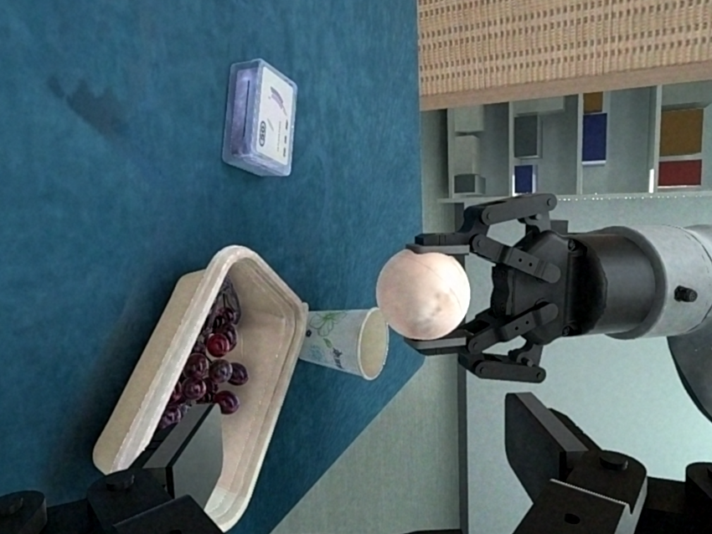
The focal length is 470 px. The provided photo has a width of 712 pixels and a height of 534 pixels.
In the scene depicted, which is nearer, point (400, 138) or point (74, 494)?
point (74, 494)

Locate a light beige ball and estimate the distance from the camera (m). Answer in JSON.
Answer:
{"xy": [429, 286], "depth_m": 0.287}

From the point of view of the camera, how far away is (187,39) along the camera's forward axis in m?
0.356

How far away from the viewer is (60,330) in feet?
0.924

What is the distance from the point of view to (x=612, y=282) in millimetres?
315

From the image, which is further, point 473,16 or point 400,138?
point 473,16

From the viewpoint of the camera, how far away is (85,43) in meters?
0.286

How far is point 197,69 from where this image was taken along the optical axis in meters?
0.366

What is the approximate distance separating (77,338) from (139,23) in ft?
0.696

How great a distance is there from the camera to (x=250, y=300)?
15.67 inches

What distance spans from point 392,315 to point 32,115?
23.6cm

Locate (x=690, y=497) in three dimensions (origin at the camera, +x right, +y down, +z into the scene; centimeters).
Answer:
(6.5, 4.5, 9.2)

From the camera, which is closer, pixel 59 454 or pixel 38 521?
pixel 38 521

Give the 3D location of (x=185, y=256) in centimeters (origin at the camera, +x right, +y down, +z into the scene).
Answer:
(-13.1, -0.8, 36.4)

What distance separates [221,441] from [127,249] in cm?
21.9

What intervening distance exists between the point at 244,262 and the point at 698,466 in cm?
29.5

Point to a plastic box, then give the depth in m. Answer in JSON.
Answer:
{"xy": [261, 154], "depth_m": 0.393}

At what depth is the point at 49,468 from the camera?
0.280m

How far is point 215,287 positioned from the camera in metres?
0.312
